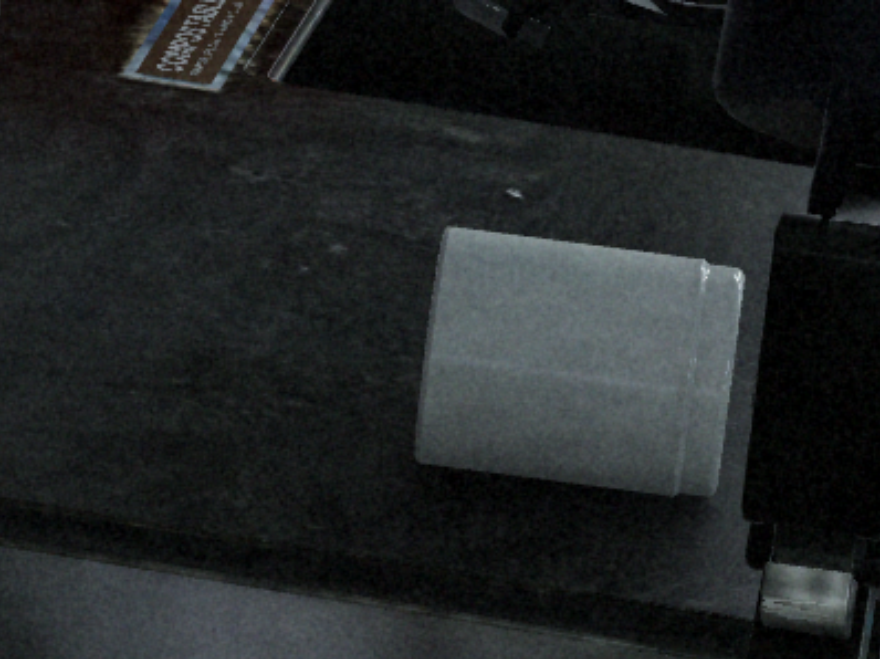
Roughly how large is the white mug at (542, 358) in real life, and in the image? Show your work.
Physical size ≈ 8.8 cm
Edge pixels: (426, 344), (731, 383)
Size in pixels = √((731 - 426)² + (383 - 344)²) = 307 px
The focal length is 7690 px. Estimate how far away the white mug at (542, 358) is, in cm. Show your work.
Depth = focal length × physical size / size in pixels = 7690 × 8.8 / 307 = 220.4 cm
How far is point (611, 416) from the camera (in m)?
2.20
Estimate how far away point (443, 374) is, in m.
2.20
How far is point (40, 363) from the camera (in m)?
2.28
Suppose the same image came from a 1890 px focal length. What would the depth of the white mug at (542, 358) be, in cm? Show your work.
Depth = focal length × physical size / size in pixels = 1890 × 8.8 / 307 = 54.2 cm
